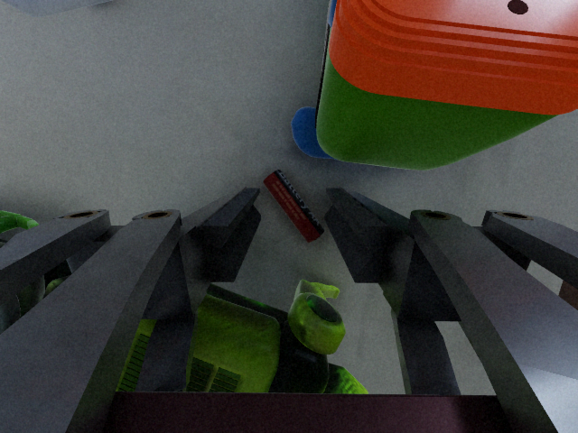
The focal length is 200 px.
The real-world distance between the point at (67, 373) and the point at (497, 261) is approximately 0.046 meters.
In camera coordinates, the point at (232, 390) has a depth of 0.066 meters.
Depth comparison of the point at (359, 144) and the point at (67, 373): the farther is the point at (359, 144).
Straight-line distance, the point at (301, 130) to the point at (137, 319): 0.100 meters.
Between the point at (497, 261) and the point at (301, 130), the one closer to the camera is the point at (497, 261).
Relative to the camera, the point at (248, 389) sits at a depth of 0.066 meters.
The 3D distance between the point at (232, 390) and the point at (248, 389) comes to 0.005 meters.
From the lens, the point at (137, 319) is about 0.022 meters away.
